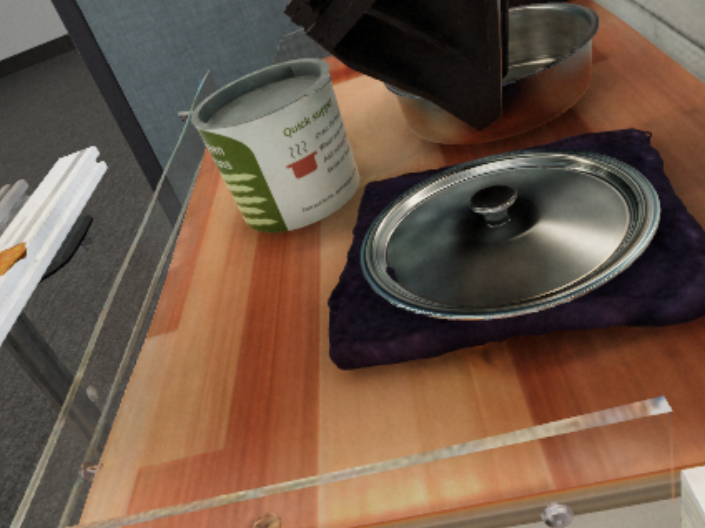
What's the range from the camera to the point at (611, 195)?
21.9 cm
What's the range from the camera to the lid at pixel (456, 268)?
20.9 cm
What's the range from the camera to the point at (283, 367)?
21.6 cm
